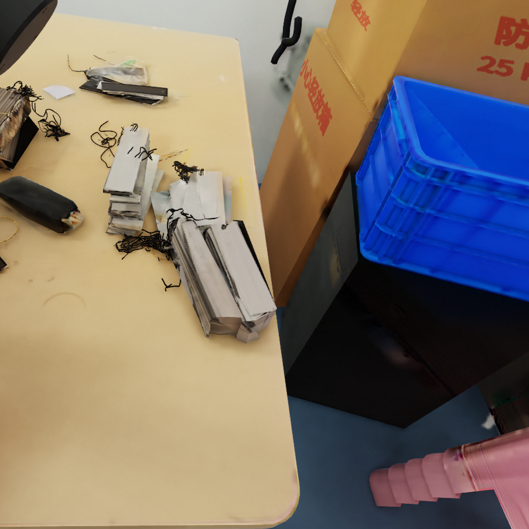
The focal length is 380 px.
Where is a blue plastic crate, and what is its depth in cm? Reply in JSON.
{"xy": [504, 227], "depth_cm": 59.3}
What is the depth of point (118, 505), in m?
0.308
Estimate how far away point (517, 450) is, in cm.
65.2
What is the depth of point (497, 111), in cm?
72.5
